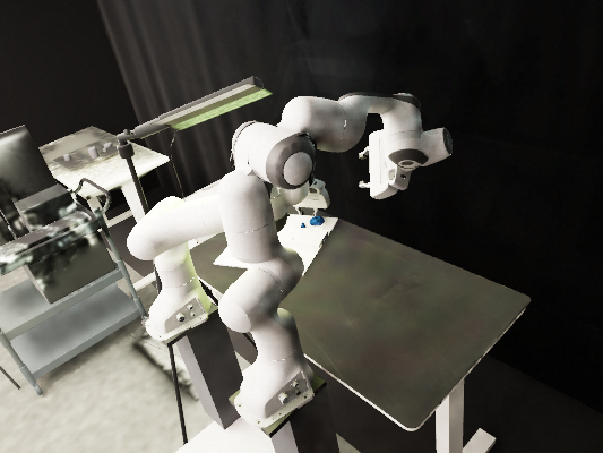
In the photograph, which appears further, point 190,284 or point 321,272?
point 321,272

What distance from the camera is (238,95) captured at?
1453 mm

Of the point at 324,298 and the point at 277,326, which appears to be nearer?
the point at 277,326

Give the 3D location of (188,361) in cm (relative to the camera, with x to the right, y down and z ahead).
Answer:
(-40.4, 48.5, 173.3)

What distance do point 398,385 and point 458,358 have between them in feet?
0.61

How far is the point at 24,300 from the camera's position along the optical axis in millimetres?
2476

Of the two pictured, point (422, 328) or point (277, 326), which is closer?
point (277, 326)

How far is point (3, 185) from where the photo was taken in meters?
2.27

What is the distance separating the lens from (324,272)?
171.0 centimetres

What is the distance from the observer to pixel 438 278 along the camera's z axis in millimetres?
1579

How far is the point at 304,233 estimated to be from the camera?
1910 millimetres

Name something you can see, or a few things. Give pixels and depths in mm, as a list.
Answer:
- light stand (191, 113): 1533 mm

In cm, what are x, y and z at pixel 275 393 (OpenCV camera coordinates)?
(-6.4, 41.7, 119.8)

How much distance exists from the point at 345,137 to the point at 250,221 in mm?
272

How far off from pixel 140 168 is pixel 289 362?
1987 millimetres

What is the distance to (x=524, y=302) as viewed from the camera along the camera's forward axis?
1.42 meters

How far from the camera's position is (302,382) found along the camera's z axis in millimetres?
1241

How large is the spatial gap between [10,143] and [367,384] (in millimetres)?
1963
